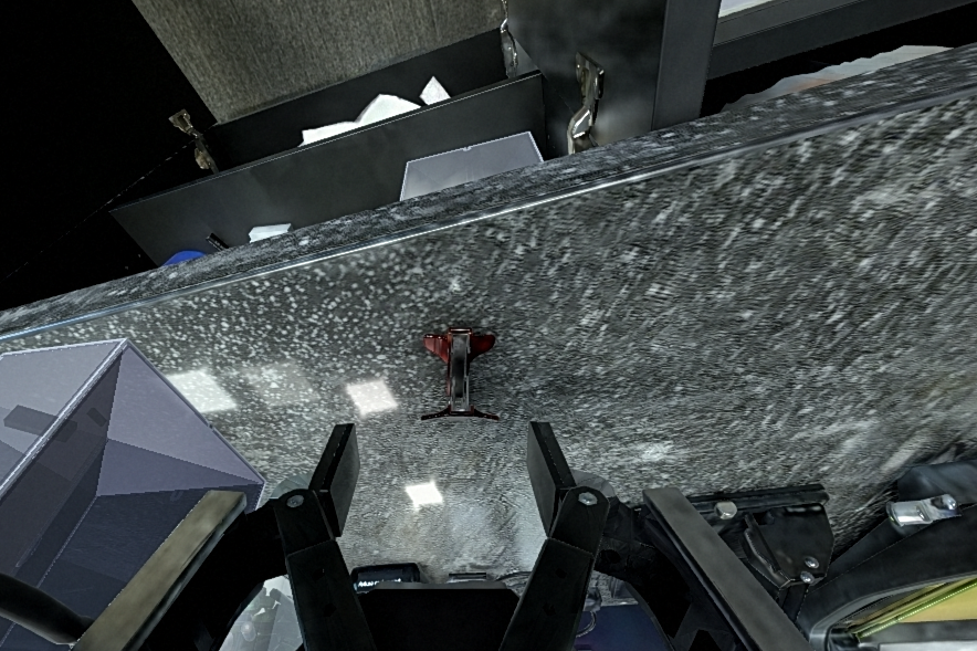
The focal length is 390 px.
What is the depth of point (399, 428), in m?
0.262
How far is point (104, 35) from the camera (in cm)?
59.4
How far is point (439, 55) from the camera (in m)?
0.696
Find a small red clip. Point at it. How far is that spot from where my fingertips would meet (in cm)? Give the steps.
Where the fingertips would meet: pixel (443, 433), depth ≈ 16.1 cm
Small red clip: pixel (455, 357), depth ≈ 20.6 cm
Ahead = object depth - fingertip depth = 20.6 - 16.1 = 4.5 cm
Right of the fingertips ≈ 0.6 cm
Down from the fingertips ≈ -3.4 cm
Distance = √(ahead² + right² + down²) = √(4.5² + 0.6² + (-3.4)²) = 5.7 cm
